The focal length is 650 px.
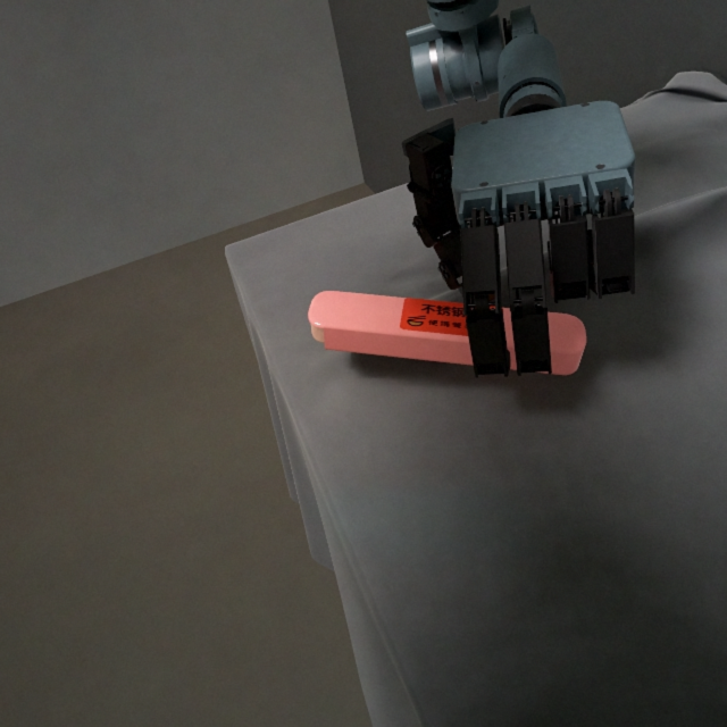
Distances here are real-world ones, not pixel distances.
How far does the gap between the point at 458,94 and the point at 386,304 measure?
0.779ft

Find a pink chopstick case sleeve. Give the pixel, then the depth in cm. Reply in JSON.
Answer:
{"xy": [361, 322], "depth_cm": 45.3}

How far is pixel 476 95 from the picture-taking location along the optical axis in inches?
22.53

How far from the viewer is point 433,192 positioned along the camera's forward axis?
17.55 inches

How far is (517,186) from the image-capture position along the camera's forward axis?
1.264 ft

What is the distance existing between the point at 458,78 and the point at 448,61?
0.054ft

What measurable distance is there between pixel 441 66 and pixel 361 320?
25.8cm

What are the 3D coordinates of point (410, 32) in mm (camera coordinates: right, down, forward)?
(41, -286, 558)

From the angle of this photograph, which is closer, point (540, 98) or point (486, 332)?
point (486, 332)

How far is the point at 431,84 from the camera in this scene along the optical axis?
22.34 inches

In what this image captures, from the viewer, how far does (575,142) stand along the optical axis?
401 millimetres

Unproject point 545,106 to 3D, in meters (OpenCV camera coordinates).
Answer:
(0.124, -0.175, 0.441)

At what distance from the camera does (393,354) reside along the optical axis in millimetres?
461

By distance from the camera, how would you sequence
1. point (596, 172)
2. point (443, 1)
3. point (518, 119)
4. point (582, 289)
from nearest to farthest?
point (596, 172) → point (582, 289) → point (518, 119) → point (443, 1)

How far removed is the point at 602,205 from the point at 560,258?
3.7 cm

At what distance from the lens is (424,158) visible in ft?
1.415

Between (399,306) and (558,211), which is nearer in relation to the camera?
(558,211)

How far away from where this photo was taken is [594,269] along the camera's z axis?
39.6 cm
